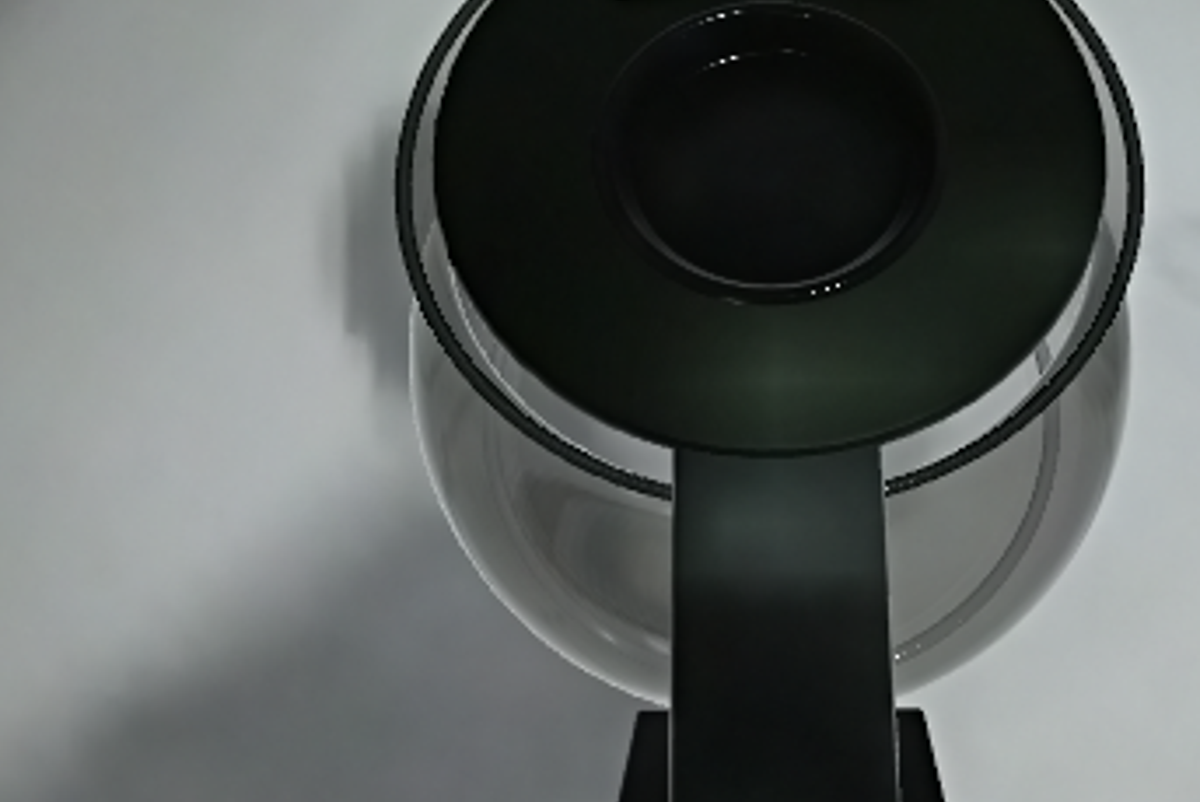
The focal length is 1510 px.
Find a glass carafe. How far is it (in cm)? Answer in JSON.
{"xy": [687, 176], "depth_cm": 20.2}
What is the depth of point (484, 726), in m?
0.324
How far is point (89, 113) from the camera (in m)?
0.399
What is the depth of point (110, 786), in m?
0.320
